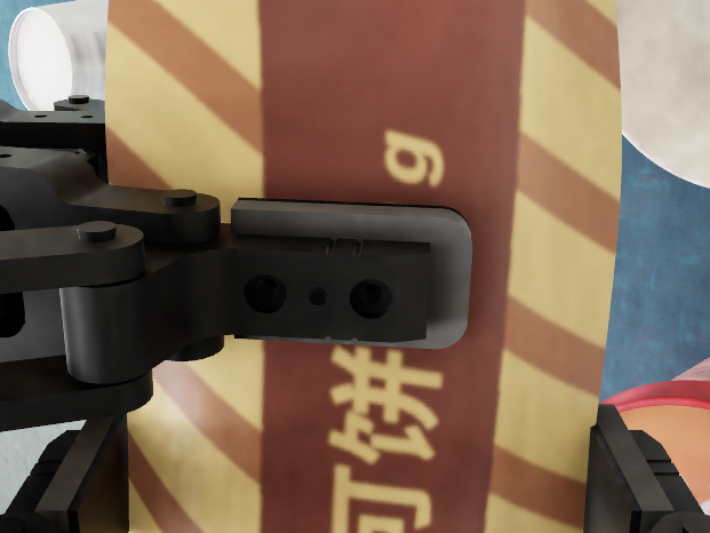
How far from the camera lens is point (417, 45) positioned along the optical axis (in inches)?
5.48

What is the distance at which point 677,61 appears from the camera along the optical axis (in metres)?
0.330

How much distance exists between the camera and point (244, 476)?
14.8cm

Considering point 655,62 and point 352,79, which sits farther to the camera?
point 655,62

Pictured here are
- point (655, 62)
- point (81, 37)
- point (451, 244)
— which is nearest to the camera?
point (451, 244)

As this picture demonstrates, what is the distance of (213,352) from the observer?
13.8 centimetres

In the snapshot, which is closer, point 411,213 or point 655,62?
point 411,213

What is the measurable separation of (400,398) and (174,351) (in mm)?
39

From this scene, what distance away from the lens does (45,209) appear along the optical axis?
0.133m

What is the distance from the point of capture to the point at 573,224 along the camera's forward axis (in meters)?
0.146

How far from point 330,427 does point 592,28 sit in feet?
0.259

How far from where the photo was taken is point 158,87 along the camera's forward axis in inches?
5.73

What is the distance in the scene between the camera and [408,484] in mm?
147

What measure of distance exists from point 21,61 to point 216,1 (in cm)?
33.1

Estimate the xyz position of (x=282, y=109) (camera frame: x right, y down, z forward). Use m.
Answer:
(-0.012, -0.026, 0.142)

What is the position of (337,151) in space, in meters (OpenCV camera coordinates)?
(-0.003, -0.019, 0.141)

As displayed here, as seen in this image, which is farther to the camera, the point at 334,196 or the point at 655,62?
the point at 655,62

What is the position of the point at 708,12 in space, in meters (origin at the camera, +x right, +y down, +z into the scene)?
(0.132, -0.095, 0.326)

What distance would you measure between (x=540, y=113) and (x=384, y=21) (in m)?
0.029

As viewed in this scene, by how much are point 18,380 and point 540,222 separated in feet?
0.272

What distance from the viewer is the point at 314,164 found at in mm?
142

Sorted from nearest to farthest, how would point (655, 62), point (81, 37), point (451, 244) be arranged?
point (451, 244) → point (655, 62) → point (81, 37)
